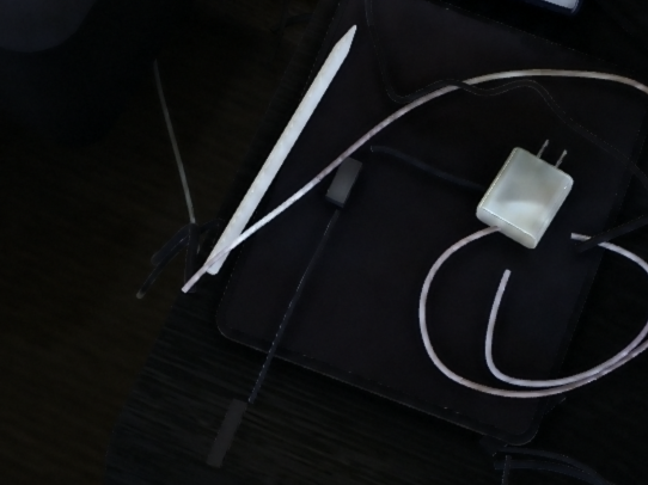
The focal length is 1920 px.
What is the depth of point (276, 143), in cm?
116.1
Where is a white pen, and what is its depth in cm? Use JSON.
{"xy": [297, 129], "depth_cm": 116.2}
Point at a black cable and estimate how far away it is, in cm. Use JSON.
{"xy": [416, 94], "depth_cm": 115.4}
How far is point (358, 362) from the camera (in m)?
1.133
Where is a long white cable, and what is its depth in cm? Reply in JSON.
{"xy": [526, 72], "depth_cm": 118.2}
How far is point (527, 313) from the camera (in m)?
1.145
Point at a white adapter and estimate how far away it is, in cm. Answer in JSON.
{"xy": [537, 194], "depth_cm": 113.9}
